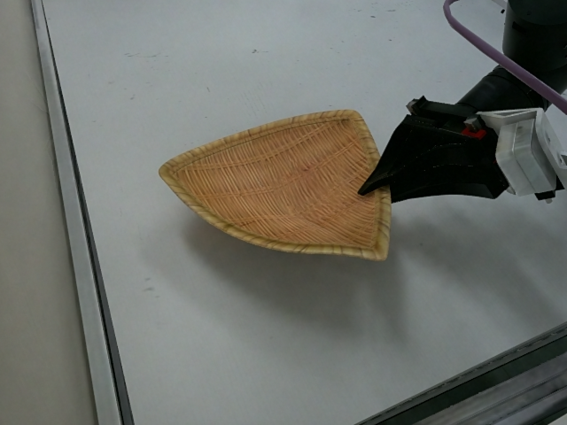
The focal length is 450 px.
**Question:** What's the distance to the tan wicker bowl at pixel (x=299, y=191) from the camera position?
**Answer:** ~47.9 cm

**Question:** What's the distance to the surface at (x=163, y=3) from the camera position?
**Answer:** ~76.8 cm

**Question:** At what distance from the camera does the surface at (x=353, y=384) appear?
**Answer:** ~36.9 cm

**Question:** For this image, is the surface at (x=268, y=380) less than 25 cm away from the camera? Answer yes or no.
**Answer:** no

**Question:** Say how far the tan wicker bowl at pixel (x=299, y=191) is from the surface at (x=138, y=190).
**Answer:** ~17.8 cm

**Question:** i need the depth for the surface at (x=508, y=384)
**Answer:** ~41.1 cm

